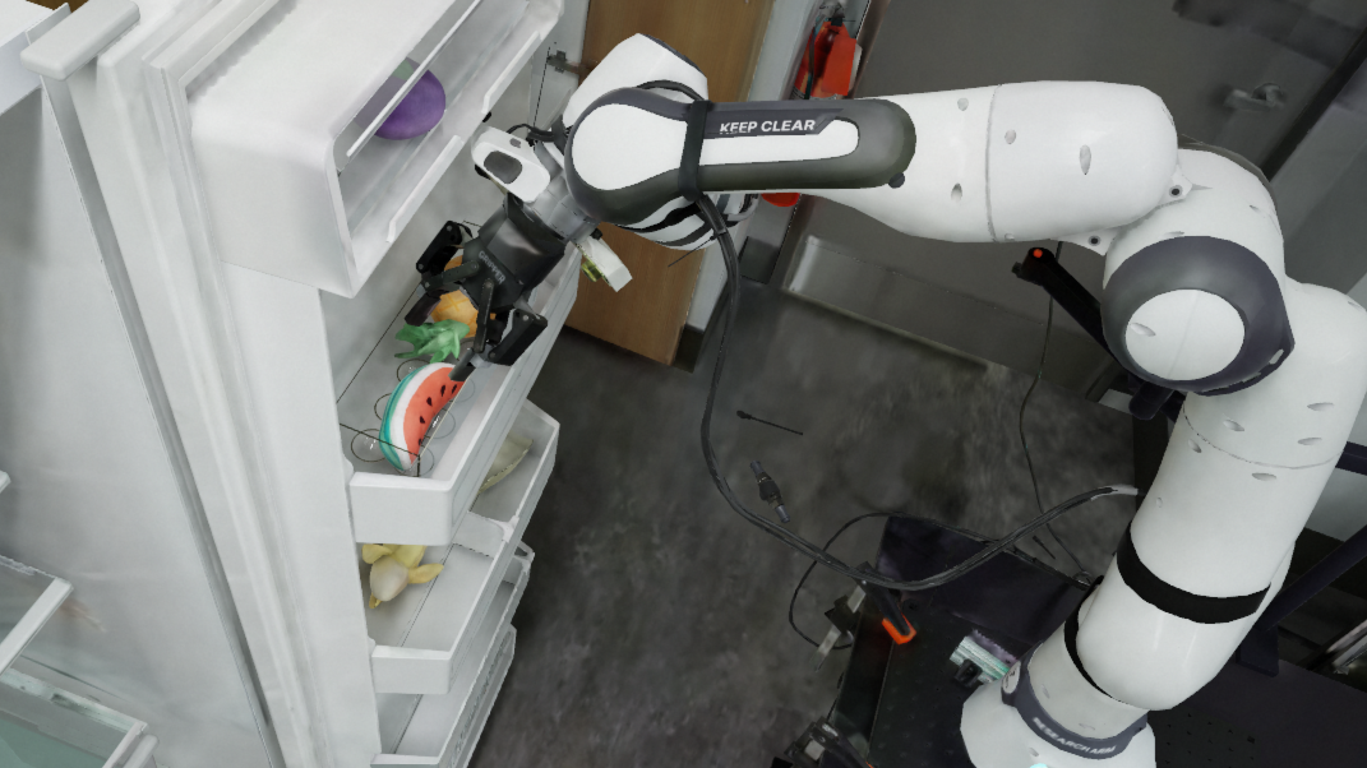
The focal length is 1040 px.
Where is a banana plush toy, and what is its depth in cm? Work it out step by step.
Position in the image: (389, 581)
Edges: (370, 576), (442, 565)
Size in pixels = sqrt((442 - 370)**2 + (576 - 565)**2) = 73 px
Real size ~ 9.4 cm
Distance = focal length * real size / size in pixels = 1040 * 9.4 / 73 = 133.9 cm
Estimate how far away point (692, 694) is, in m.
2.273
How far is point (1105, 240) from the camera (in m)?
0.738
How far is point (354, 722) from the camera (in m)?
1.339
